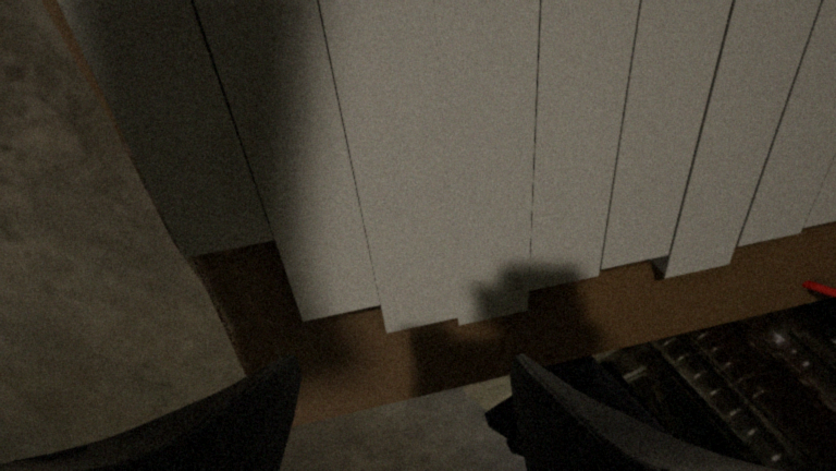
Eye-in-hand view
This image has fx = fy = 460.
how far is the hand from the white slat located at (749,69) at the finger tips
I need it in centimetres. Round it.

21

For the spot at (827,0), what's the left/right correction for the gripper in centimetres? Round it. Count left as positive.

-18

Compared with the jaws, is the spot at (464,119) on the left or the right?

right

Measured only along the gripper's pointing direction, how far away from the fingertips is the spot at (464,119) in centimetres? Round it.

10

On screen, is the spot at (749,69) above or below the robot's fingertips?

above

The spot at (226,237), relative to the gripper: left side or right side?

left

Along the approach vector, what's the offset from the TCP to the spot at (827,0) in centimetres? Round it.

14

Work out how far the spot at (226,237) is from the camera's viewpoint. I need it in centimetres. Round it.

21

